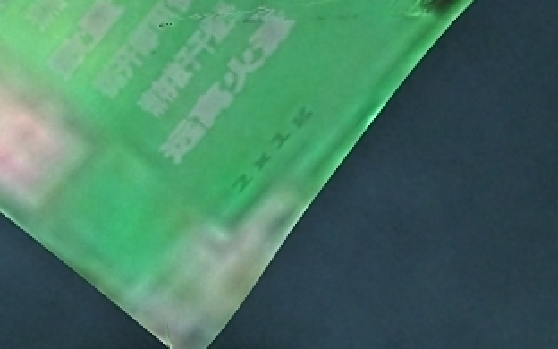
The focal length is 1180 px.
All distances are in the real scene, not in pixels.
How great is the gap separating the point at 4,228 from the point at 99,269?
19 mm

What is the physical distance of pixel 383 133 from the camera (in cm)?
21.0

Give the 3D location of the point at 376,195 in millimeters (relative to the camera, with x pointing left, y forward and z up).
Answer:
(-17, 213, -4)

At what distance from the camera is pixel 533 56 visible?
20.8 cm

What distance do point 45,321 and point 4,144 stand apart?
3.5 centimetres

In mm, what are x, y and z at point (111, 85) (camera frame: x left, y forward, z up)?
(29, 202, 15)

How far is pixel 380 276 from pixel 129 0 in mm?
67

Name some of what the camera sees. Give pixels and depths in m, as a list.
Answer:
- green square packet (217,27): 0.200 m

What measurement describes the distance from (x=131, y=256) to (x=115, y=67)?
0.034 meters

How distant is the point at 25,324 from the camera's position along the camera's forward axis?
0.216m

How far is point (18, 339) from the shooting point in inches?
8.52

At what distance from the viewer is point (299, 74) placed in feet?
0.664

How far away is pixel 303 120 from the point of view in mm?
205

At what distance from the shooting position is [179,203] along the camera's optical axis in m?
0.207

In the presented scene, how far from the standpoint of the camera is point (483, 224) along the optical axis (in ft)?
0.704
